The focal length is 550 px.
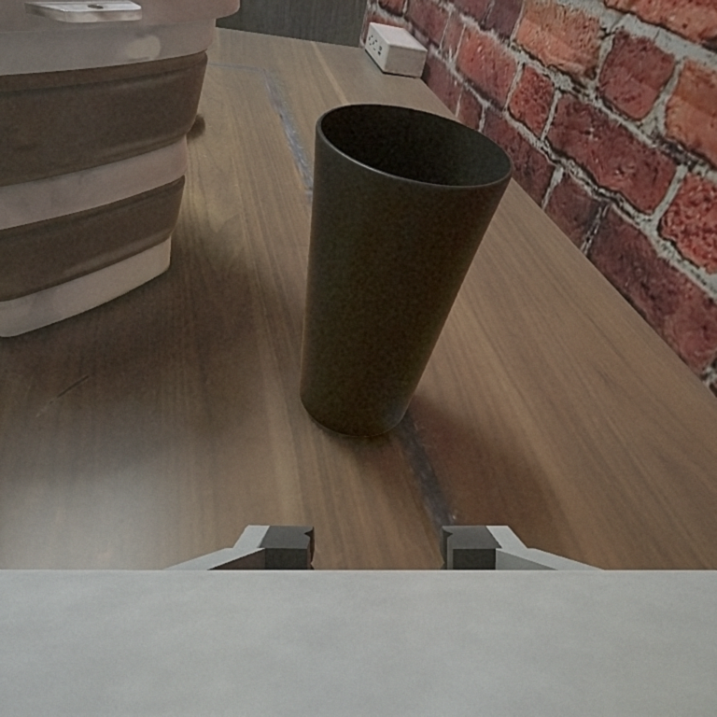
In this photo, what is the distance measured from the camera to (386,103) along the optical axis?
817mm

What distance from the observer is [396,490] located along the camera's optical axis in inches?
12.12

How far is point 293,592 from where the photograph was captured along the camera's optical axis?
6.4 cm

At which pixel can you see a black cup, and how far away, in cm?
(416, 223), 22.3 cm

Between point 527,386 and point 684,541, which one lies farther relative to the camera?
point 527,386

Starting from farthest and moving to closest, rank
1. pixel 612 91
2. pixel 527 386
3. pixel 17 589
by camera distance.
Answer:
pixel 612 91 > pixel 527 386 > pixel 17 589

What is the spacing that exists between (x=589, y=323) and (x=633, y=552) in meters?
0.220

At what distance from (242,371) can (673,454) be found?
0.295 metres

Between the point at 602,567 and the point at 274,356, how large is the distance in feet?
0.768

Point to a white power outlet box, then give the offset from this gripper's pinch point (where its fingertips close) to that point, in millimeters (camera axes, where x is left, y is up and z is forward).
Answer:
[399, 61], offset (-64, 546, 794)

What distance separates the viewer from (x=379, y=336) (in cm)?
26.9

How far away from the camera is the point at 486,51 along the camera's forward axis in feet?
2.450

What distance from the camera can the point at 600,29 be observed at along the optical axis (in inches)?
20.91

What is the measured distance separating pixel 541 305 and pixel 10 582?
46.5cm

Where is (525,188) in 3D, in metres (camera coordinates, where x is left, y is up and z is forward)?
(-0.205, 0.210, 0.671)

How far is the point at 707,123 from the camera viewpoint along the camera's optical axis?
43.9 centimetres

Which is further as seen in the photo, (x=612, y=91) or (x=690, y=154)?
(x=612, y=91)

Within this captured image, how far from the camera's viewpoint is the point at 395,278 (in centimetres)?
24.4

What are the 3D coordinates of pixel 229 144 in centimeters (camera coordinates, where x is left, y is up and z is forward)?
(14.5, 24.0, 61.0)
